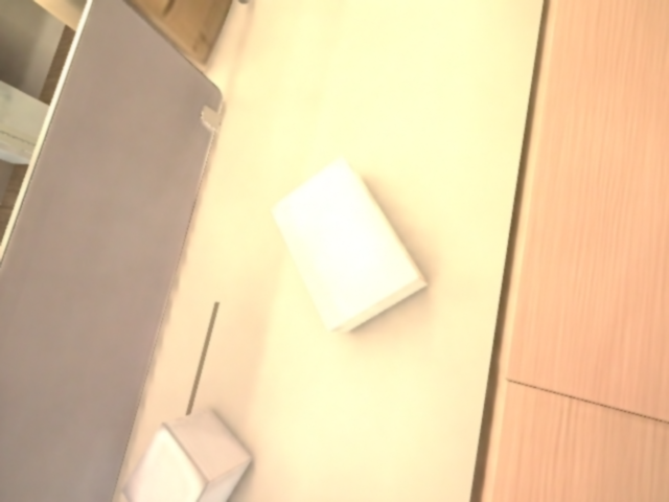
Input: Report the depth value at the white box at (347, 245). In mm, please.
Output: 532 mm
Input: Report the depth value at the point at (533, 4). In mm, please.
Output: 585 mm
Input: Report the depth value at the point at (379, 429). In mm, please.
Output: 538 mm
